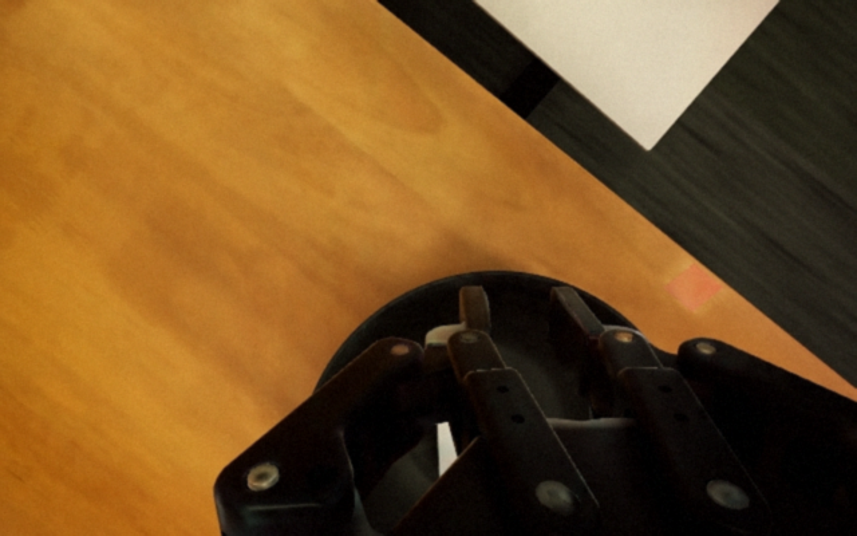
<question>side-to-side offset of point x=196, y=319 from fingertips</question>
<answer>163 millimetres to the left</answer>
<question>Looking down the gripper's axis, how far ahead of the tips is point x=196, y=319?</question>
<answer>85 millimetres</answer>
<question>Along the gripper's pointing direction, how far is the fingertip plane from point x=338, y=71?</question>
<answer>132 millimetres</answer>
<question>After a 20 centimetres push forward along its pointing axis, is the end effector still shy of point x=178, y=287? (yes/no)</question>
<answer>no</answer>
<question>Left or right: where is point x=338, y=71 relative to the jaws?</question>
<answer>left</answer>
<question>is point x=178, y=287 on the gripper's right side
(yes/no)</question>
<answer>no</answer>
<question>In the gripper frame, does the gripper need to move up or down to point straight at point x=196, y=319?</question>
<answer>down</answer>
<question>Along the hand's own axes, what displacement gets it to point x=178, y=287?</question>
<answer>172 millimetres to the left, 27 millimetres down and 91 millimetres forward</answer>
